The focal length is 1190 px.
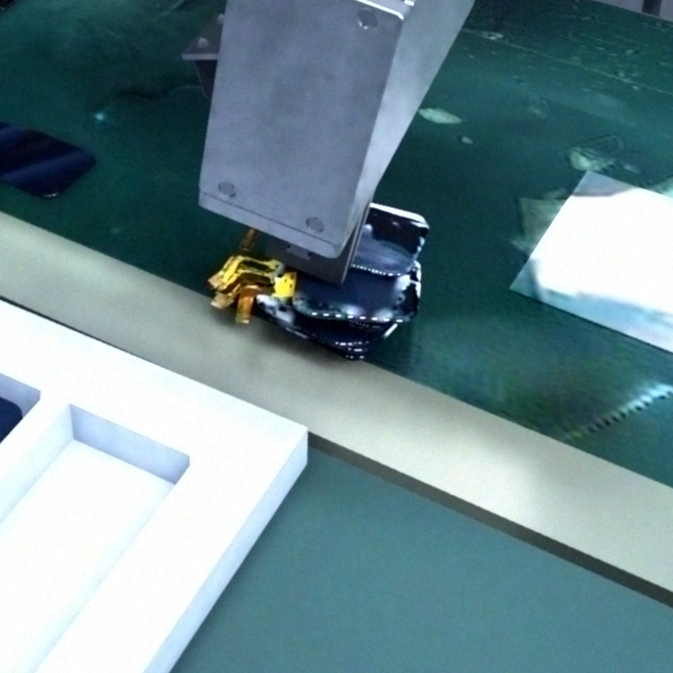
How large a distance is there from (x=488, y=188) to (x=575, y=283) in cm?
7.0

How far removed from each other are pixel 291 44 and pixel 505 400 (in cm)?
20.1

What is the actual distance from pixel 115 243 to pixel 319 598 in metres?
0.188

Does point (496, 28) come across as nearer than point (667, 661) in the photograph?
No

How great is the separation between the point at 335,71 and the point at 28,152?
0.290 metres

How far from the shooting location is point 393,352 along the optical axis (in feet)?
1.532

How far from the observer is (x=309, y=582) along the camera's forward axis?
15.86 inches

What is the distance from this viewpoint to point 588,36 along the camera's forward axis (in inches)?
24.88

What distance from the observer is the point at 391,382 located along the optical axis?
0.455 m

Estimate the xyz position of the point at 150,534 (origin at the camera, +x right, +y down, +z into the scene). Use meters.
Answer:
(-0.060, 0.064, 0.387)

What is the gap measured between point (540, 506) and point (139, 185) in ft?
0.768

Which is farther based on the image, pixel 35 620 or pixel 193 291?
pixel 193 291

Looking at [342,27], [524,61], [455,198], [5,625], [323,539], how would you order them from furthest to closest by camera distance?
[524,61] → [455,198] → [323,539] → [5,625] → [342,27]

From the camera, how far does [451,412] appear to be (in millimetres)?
446

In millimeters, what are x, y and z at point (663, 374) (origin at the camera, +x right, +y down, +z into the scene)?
(126, 15, 463)

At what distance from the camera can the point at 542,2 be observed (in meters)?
0.655

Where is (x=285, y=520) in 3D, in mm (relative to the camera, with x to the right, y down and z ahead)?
(-18, 64, 420)

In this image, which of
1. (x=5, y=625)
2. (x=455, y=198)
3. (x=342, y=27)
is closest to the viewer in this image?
(x=342, y=27)

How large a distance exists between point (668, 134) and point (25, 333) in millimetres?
318

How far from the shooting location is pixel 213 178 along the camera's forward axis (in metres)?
0.330

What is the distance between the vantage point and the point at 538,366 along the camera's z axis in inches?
18.28

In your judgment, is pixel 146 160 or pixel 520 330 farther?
pixel 146 160

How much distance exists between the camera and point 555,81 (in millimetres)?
602
